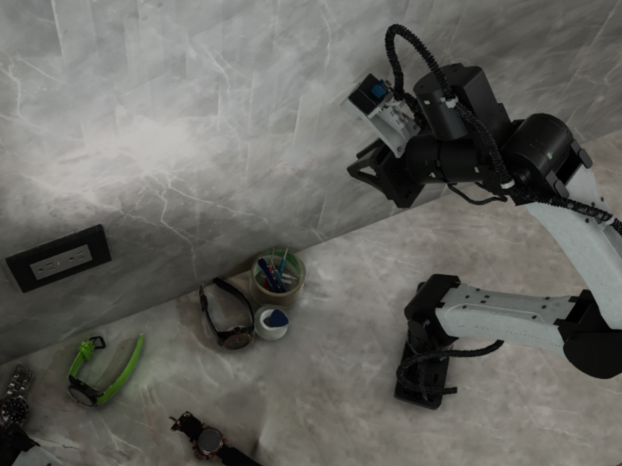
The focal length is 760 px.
How far is pixel (419, 251) located from the packing tape roll at (262, 297), in centimeters? Use a full sentence.
Answer:
A straight line from pixel (419, 251) to the packing tape roll at (262, 297) would be 28.5 centimeters long.
What's the depth to the packing tape roll at (262, 297), in centimeters? Use a full sentence.
Answer:
The range from the camera to the packing tape roll at (262, 297) is 117.9 centimeters.
Which is at less depth: pixel (332, 412) or the wall socket at (25, 263)? Use a full sentence.
Answer:
The nearer to the camera, of pixel (332, 412) and the wall socket at (25, 263), is the wall socket at (25, 263).
How far is the black watch at (246, 334) from where the picture was taken, in centimeters? Use a full sentence.
Answer:
In camera coordinates, the black watch at (246, 334) has a depth of 113.4 centimeters.
